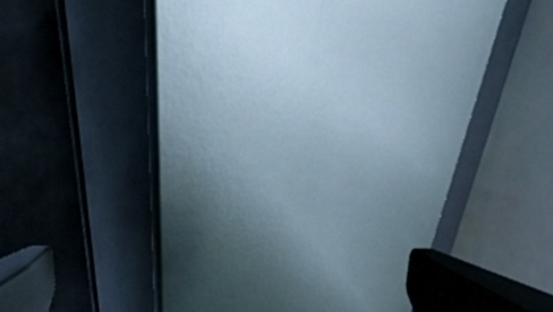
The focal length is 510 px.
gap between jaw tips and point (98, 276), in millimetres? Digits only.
42
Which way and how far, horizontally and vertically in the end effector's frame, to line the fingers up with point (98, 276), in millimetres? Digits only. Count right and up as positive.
(-34, -13)
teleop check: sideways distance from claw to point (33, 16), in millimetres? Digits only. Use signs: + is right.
-40
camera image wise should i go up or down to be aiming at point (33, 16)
up
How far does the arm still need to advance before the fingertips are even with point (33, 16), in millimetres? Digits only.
8
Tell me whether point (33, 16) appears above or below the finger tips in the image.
above
